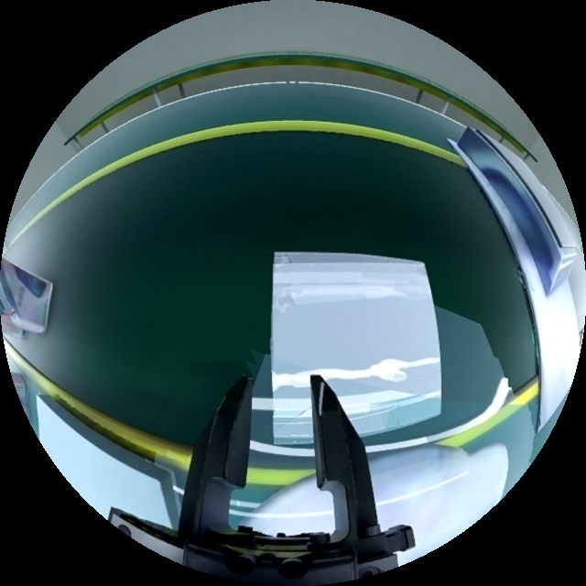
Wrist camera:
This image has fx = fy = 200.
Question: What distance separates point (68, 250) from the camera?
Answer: 6.1 inches from the camera.

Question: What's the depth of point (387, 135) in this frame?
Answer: It's about 8.3 inches away.

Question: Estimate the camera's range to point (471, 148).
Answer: It's 7.7 inches away.

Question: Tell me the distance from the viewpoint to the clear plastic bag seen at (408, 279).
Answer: About 5.2 inches.

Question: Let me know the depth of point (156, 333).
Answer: It's about 4.9 inches away.

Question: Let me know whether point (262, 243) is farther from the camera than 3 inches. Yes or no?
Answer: yes

